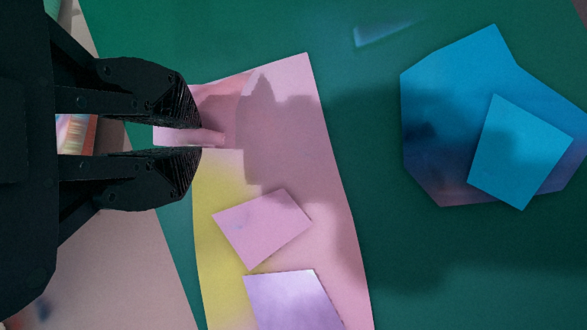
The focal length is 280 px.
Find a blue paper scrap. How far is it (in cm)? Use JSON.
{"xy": [513, 176], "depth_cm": 22.3}
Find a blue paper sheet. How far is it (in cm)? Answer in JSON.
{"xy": [439, 162], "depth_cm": 23.3}
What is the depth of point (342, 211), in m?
0.24
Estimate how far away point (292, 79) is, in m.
0.25
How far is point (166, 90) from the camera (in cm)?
13.7
